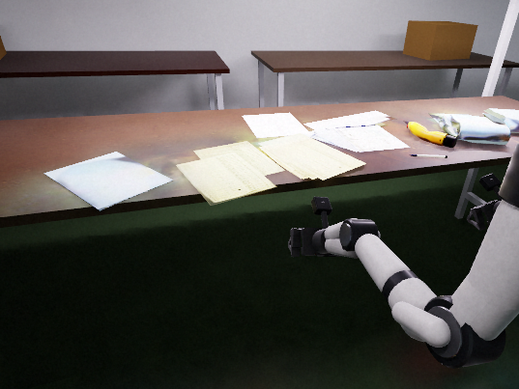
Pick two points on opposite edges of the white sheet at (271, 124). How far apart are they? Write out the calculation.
Physical span ≈ 21.6 cm
Opposite edges: (249, 126), (301, 123)
Apparent span = √((301 − 249)² + (126 − 123)²) = 52 px
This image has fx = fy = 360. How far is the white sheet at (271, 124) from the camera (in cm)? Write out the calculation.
Distance = focal length × physical span / apparent span = 360 × 21.6 / 52 = 149.5 cm
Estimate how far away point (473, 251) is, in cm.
216.6
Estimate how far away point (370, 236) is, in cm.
67.2
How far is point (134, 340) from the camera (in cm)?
151.7
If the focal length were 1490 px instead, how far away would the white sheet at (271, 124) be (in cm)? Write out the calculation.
Distance = focal length × physical span / apparent span = 1490 × 21.6 / 52 = 618.9 cm
